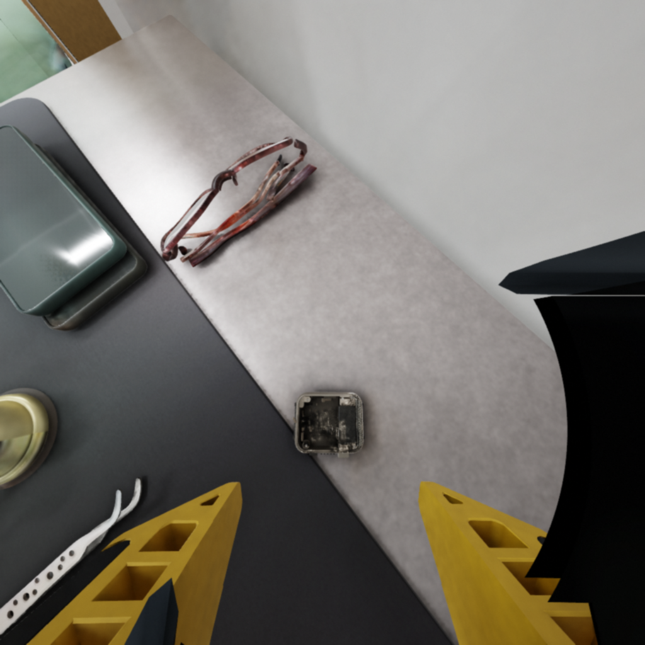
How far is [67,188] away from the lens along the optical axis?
0.511ft

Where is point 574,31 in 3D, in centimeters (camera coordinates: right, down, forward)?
(11.2, -13.0, 8.8)

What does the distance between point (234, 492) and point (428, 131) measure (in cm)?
25.9

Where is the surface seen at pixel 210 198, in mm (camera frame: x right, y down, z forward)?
(-78, -87, 138)

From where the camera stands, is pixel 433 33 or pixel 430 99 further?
pixel 430 99

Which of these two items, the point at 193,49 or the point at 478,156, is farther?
the point at 193,49

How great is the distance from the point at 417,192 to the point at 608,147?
0.377 ft

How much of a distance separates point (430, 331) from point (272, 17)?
335 mm

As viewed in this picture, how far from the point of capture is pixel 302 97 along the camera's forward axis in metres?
0.229

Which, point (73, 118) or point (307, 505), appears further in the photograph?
point (73, 118)

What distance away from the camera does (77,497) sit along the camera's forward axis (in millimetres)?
126

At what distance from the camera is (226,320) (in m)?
0.154

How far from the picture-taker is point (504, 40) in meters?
0.103

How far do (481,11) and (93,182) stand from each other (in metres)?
0.303

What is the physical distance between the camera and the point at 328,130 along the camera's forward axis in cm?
23.0

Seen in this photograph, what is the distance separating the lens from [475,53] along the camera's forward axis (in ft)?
0.370

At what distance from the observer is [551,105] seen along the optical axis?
0.343 feet
